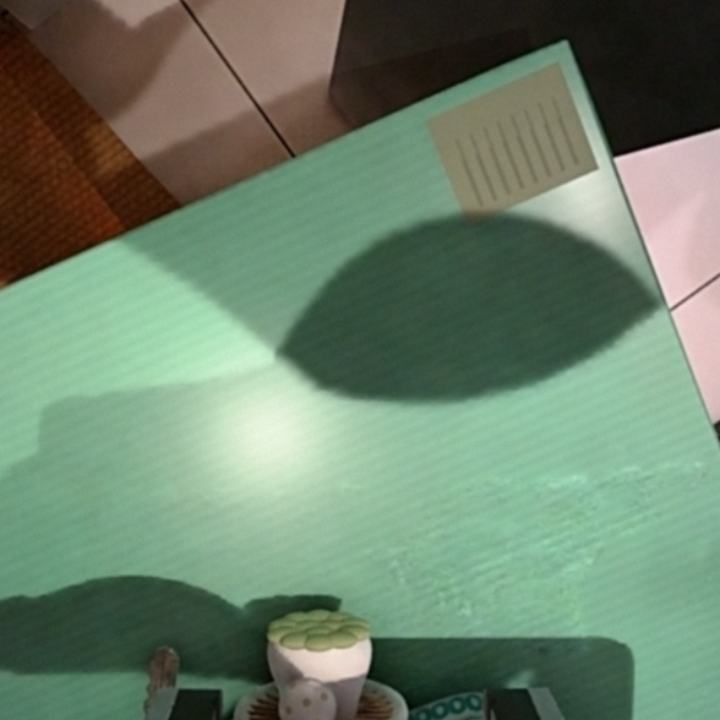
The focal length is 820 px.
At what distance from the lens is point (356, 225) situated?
199mm

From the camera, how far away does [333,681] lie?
0.606ft

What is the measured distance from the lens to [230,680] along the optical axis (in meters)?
0.215

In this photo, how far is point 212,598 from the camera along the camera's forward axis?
21.2cm

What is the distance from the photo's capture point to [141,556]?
20.9cm

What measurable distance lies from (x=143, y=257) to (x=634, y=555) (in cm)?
14.5

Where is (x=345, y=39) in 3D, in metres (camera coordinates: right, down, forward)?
(-0.010, -0.216, 0.560)

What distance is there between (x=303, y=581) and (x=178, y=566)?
0.032m

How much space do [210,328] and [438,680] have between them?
0.109 metres

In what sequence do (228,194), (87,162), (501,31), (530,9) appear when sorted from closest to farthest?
(228,194) < (530,9) < (501,31) < (87,162)

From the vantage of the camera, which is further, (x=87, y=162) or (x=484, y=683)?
(x=87, y=162)

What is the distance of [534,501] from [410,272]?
0.066 m

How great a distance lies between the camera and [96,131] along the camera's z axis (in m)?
0.774

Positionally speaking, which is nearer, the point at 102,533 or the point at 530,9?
the point at 102,533

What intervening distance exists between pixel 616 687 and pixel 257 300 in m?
0.138

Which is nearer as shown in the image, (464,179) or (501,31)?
(464,179)

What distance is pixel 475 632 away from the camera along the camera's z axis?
215 millimetres

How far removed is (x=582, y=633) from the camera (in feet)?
0.708

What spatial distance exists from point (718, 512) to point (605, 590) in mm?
35

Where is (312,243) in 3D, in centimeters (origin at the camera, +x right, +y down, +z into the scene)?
(-1.1, -2.8, 20.0)

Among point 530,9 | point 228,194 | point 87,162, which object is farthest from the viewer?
point 87,162

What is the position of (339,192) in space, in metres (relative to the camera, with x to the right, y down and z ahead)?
(-0.005, -0.040, 0.198)

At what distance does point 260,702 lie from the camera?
0.199 metres
